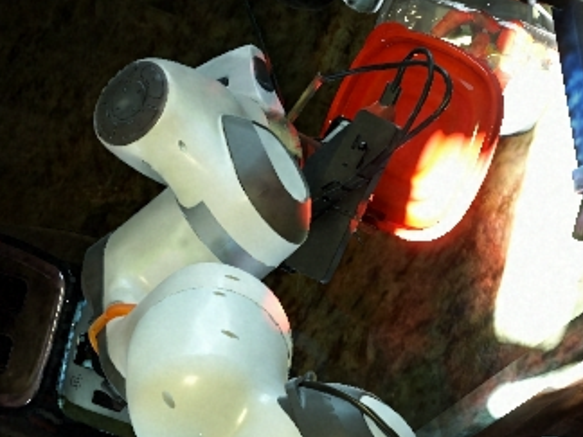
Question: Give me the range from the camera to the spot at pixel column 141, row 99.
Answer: 3.01 m

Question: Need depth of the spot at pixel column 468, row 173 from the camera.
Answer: 3.27 m

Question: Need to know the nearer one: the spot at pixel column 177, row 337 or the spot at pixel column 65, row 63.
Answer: the spot at pixel column 177, row 337

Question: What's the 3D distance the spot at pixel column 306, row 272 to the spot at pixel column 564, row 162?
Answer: 0.34 m

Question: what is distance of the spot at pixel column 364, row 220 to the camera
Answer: 3.31 m

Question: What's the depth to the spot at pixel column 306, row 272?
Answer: 3.11 m

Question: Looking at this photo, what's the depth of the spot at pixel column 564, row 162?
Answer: 3.36 m

